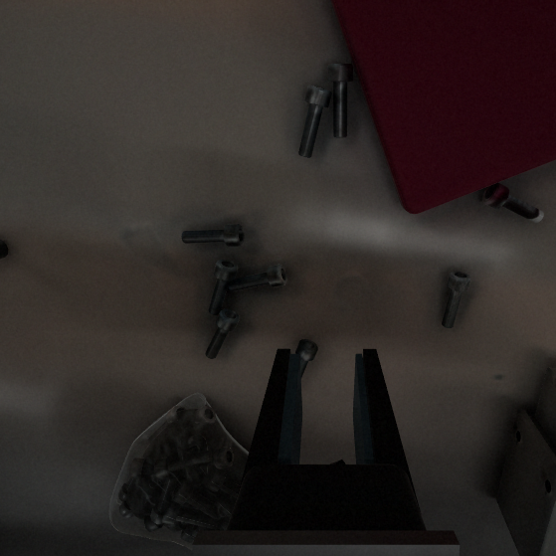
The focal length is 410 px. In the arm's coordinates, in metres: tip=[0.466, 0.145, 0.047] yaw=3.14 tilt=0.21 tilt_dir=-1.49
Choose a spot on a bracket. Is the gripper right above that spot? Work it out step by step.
Bracket: pixel (537, 467)
Spot straight below the gripper: (329, 315)
Gap right in the picture: about 0.094 m
Gap up in the picture: about -0.062 m
Picture right, in the arm's axes = (cos(yaw), sin(yaw)) = (cos(3.14), sin(3.14)) = (-1.000, 0.002)
Picture up, in the arm's axes = (-sin(yaw), cos(yaw)) = (-0.002, -1.000)
Move = gap right * picture right + gap up * picture up = 0.094 * (-1.000, 0.002) + (-0.062) * (-0.002, -1.000) = (-0.094, 0.062) m
Goal = tip + move = (0.466, 0.145) + (-0.094, 0.062) = (0.372, 0.207) m
Distance to move = sqrt((-0.094)^2 + 0.062^2) = 0.113 m
Lined up (within 0.02 m)? 0.113 >= 0.02, so no
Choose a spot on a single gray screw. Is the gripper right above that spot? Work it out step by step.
Single gray screw: pixel (459, 278)
Spot straight below the gripper: (329, 315)
Gap right in the picture: about 0.056 m
Gap up in the picture: about 0.022 m
Picture right, in the arm's axes = (cos(yaw), sin(yaw)) = (cos(3.14), sin(3.14)) = (-1.000, 0.002)
Picture up, in the arm's axes = (-sin(yaw), cos(yaw)) = (-0.002, -1.000)
Move = gap right * picture right + gap up * picture up = 0.056 * (-1.000, 0.002) + 0.022 * (-0.002, -1.000) = (-0.056, -0.022) m
Goal = tip + move = (0.466, 0.145) + (-0.056, -0.022) = (0.410, 0.123) m
Distance to move = sqrt((-0.056)^2 + (-0.022)^2) = 0.060 m
Lined up (within 0.02 m)? 0.060 >= 0.02, so no
